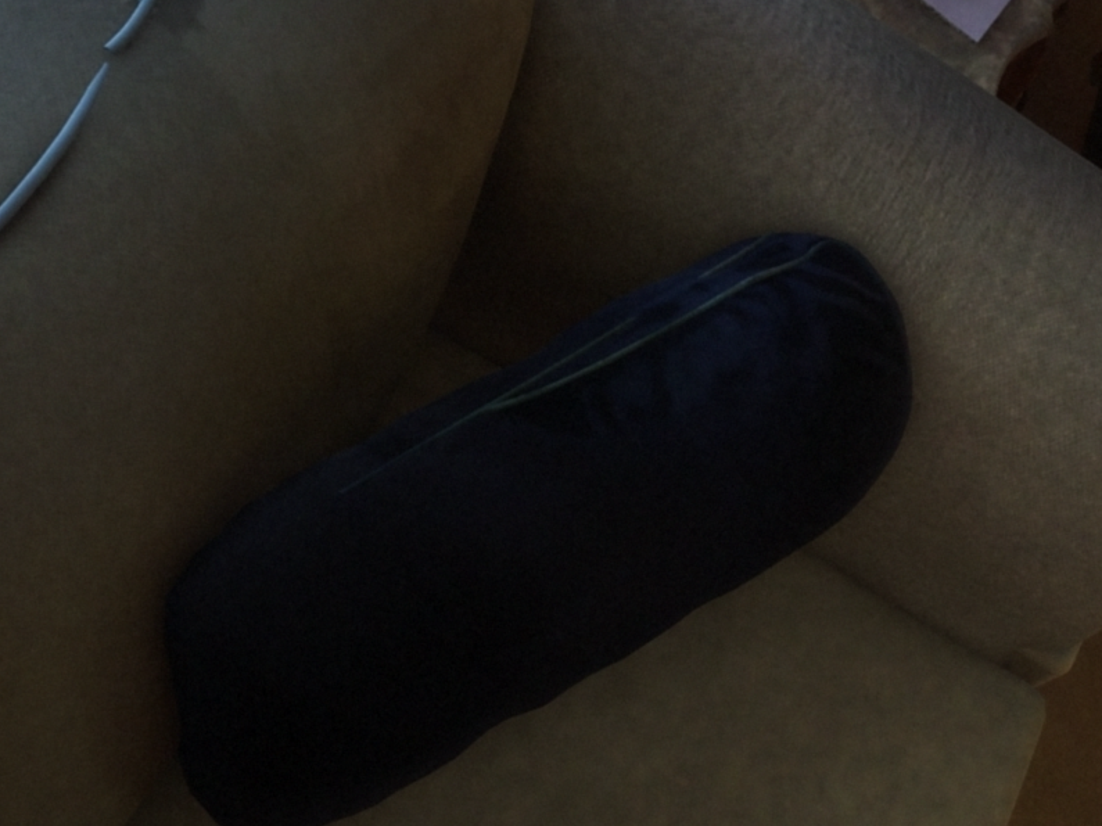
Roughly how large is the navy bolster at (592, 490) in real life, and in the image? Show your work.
Physical size: about 51.0 cm
Edge pixels: (180, 728), (902, 313)
Size in pixels = sqrt((902 - 180)^2 + (728 - 313)^2) = 833 px
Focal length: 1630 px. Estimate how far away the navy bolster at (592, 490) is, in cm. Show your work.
Depth = focal length * physical size / size in pixels = 1630 * 51.0 / 833 = 99.8 cm
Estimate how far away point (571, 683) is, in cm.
104.7
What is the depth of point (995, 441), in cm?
115.9
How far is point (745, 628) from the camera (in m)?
1.26
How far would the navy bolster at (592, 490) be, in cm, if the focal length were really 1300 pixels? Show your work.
Depth = focal length * physical size / size in pixels = 1300 * 51.0 / 833 = 79.6 cm
